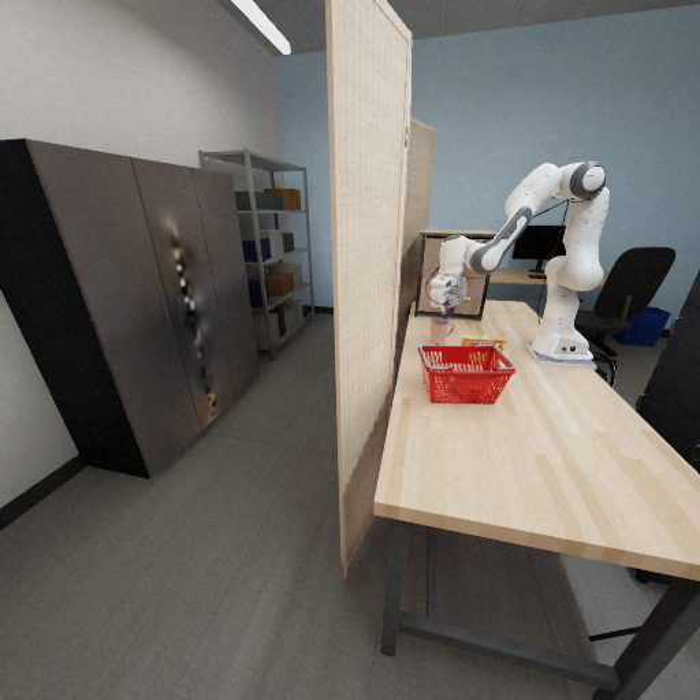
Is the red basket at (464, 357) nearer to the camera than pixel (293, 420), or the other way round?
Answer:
red basket at (464, 357)
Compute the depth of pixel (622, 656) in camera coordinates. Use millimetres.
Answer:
833
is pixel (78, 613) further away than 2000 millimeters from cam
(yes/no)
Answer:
no
